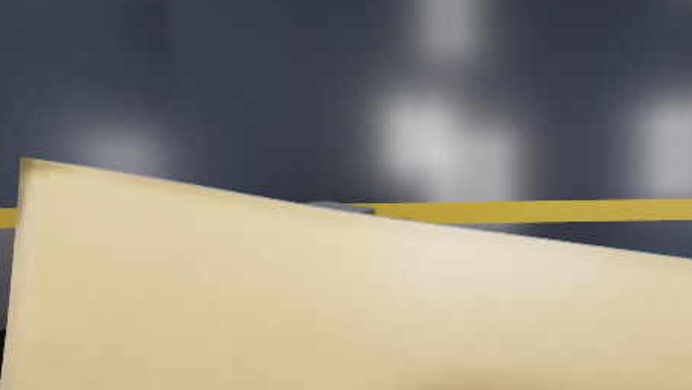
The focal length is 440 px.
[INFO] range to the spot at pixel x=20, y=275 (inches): 5
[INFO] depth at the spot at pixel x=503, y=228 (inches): 48
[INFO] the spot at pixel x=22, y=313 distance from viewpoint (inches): 5
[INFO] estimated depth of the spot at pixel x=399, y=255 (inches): 4
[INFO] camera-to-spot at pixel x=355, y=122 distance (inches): 51
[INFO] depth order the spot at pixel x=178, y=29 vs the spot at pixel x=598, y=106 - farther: spot at pixel x=178, y=29
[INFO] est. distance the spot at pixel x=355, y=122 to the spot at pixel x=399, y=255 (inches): 48
